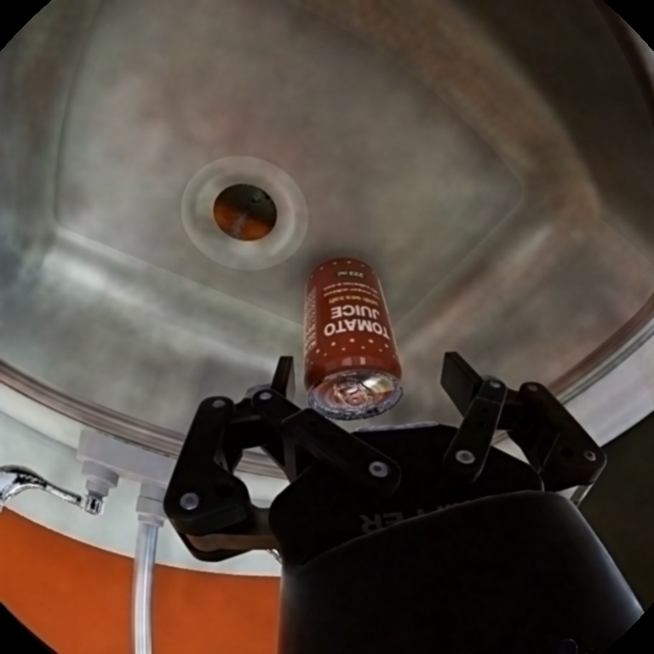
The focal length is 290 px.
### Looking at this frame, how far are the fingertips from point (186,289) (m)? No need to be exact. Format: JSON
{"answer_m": 0.16}

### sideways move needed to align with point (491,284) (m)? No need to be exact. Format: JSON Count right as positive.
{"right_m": 0.11}

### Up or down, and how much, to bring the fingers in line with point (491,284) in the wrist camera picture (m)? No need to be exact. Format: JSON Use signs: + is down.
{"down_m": -0.04}

